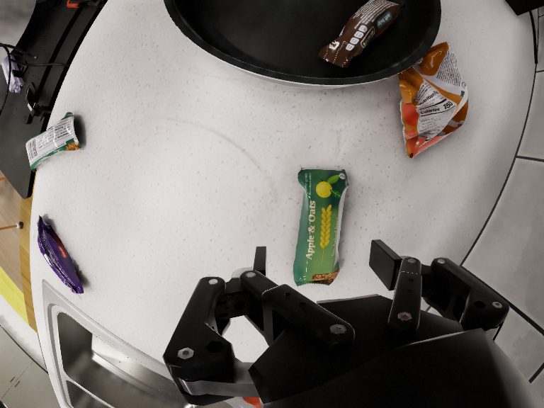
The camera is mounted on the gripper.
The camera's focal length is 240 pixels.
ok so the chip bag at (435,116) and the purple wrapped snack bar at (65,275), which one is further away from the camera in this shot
The purple wrapped snack bar is deeper.
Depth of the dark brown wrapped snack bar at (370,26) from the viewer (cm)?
That's 17.0 centimetres.
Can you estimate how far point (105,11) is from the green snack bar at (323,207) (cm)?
Approximately 37.5 centimetres.
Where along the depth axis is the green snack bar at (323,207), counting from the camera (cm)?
It's 22.2 centimetres away.
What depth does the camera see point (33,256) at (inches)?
It's 10.6 inches away.
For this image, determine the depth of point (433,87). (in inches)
Maybe 6.7 inches.
